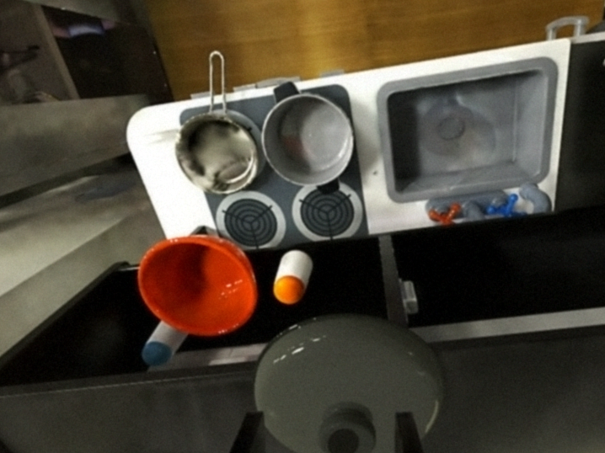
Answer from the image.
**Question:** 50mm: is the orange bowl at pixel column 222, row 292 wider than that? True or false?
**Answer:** True

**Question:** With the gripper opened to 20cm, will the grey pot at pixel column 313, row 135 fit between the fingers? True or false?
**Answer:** True

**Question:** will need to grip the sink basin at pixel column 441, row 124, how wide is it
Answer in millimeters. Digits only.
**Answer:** 257

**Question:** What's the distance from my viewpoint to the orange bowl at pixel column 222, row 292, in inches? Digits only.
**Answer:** 14.6

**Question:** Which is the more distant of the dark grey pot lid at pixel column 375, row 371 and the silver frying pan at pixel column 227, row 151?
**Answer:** silver frying pan

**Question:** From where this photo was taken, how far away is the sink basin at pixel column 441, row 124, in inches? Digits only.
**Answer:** 22.5

